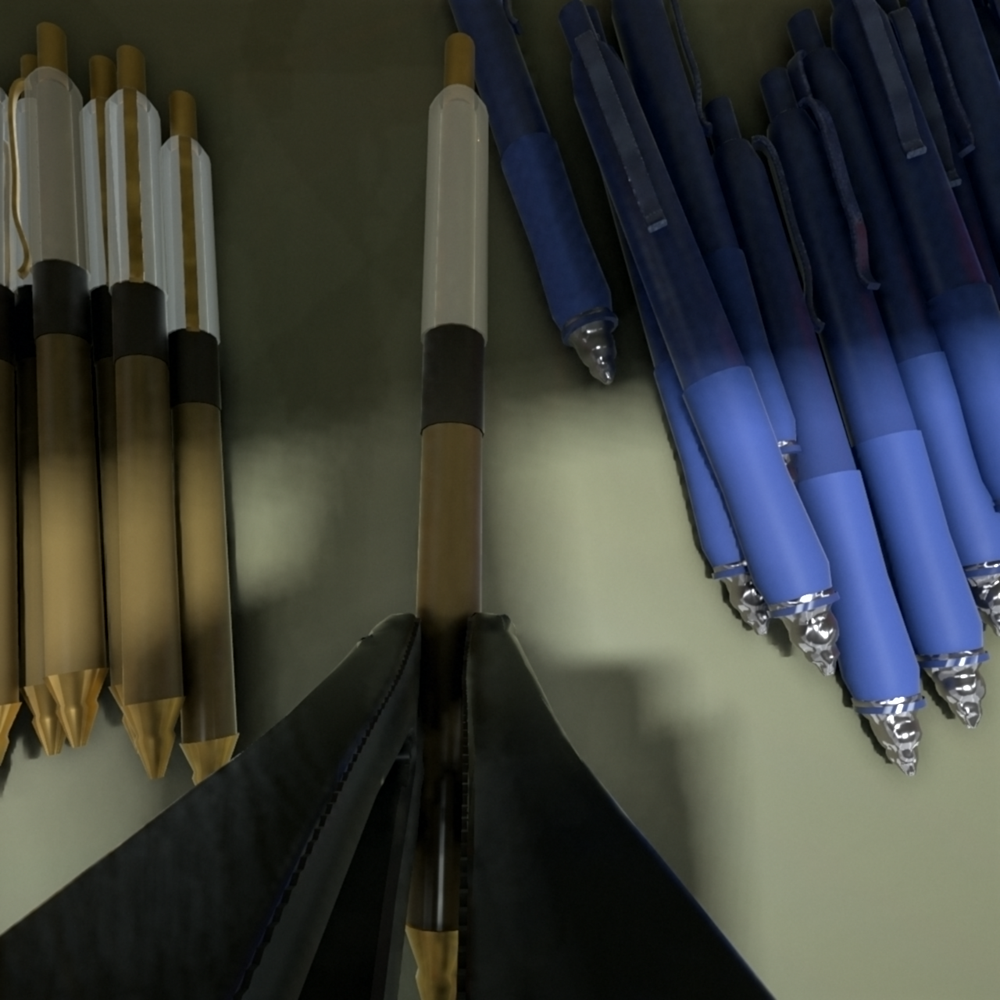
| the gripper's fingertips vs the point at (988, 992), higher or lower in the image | Higher |
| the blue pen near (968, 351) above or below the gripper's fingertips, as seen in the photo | Above |
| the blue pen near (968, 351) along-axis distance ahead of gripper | 5.7 centimetres |
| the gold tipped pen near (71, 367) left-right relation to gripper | Left |
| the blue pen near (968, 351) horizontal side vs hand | Right |
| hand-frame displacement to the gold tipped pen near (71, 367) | 7.1 centimetres left, 2.2 centimetres up, 5.1 centimetres forward |
